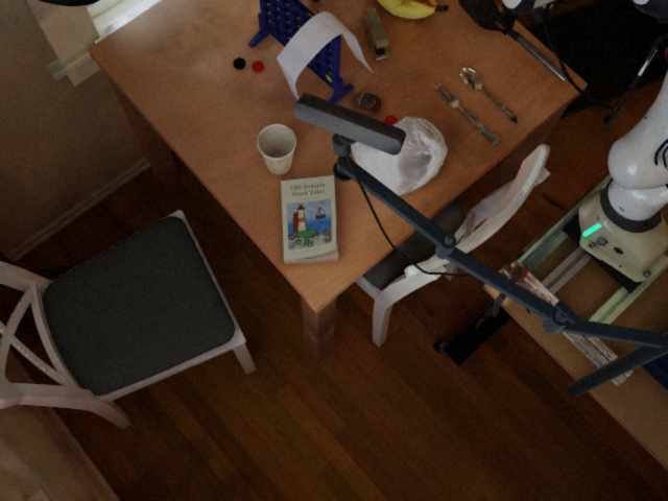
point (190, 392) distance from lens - 8ft
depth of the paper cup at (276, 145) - 6ft
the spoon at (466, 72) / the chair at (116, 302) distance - 3ft
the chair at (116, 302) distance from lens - 6ft
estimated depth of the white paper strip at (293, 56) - 5ft
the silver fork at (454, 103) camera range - 6ft
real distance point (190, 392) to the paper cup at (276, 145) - 3ft
